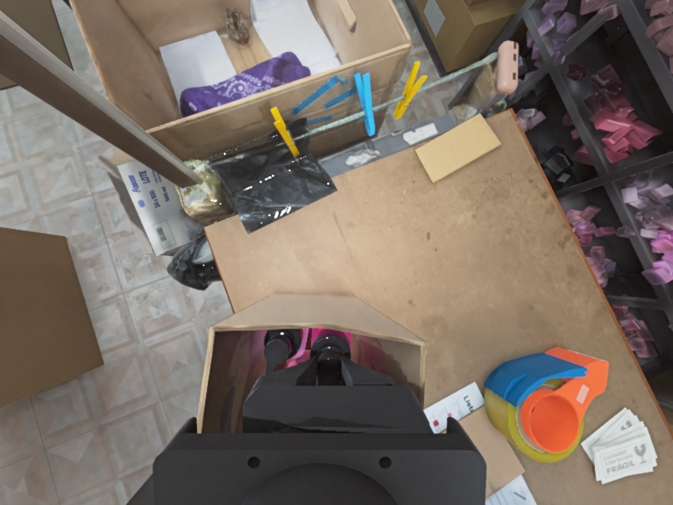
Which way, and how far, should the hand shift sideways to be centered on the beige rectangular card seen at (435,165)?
7.0 inches to the right
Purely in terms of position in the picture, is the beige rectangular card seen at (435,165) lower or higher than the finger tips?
Higher
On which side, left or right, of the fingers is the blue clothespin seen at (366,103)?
Right
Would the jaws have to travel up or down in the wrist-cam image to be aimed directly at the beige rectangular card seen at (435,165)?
Up
